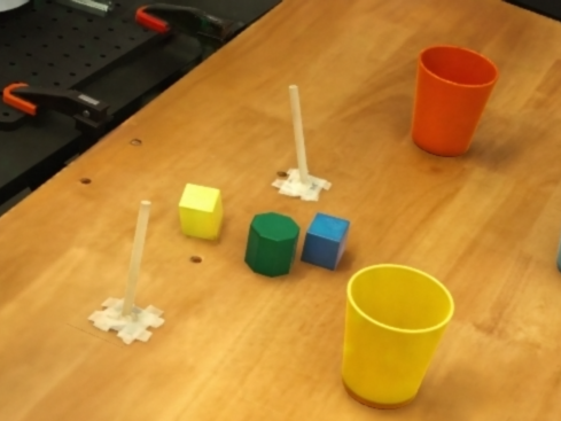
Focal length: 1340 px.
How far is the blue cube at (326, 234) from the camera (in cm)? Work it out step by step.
Physical size ≈ 4.4 cm
Edges: (318, 265), (332, 216)
Apparent size = √((332 − 318)² + (265 − 216)²) = 51 px
Depth = focal length × physical size ÷ apparent size = 1340 × 4.4 ÷ 51 = 115.6 cm
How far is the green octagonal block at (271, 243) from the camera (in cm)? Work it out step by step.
Physical size ≈ 5.2 cm
Edges: (265, 276), (277, 213)
Apparent size = √((277 − 265)² + (276 − 213)²) = 64 px
Depth = focal length × physical size ÷ apparent size = 1340 × 5.2 ÷ 64 = 108.9 cm
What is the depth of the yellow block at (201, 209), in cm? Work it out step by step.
Physical size ≈ 4.3 cm
Edges: (196, 237), (206, 187)
Apparent size = √((206 − 196)² + (237 − 187)²) = 51 px
Depth = focal length × physical size ÷ apparent size = 1340 × 4.3 ÷ 51 = 113.0 cm
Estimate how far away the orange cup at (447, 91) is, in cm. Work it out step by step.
Physical size ≈ 10.7 cm
Edges: (423, 150), (466, 48)
Apparent size = √((466 − 423)² + (150 − 48)²) = 111 px
Depth = focal length × physical size ÷ apparent size = 1340 × 10.7 ÷ 111 = 129.2 cm
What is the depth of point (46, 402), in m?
0.916
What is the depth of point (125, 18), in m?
1.402
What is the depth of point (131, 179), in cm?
114.4
